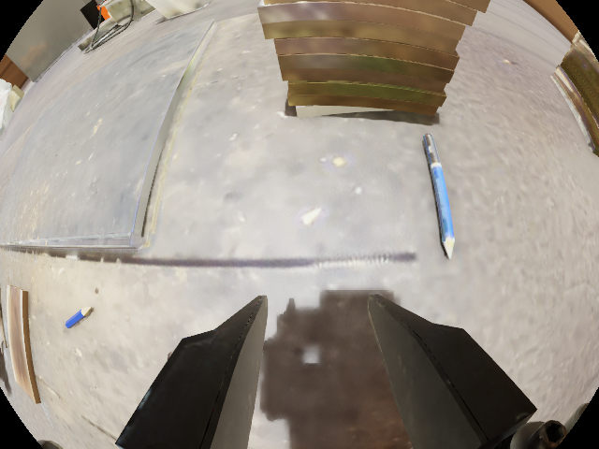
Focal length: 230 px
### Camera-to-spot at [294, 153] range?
about 16.0 centimetres

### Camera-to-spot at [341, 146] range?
about 15.8 centimetres

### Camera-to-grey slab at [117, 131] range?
about 17.8 centimetres

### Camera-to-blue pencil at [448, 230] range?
about 12.5 centimetres

